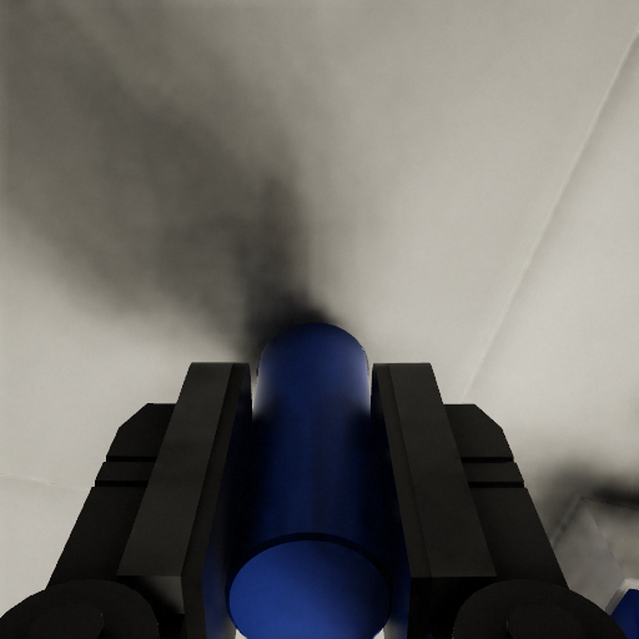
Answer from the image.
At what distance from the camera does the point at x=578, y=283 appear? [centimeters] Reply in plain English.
Approximately 12.3 centimetres.
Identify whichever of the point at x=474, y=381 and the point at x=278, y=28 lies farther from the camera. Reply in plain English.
My answer is the point at x=474, y=381.
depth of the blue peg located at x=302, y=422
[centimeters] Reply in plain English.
I'd estimate 8.4 centimetres.
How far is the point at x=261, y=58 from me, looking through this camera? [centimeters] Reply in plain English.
It's about 9.0 centimetres away.
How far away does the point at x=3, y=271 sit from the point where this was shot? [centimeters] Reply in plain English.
Approximately 10.1 centimetres.
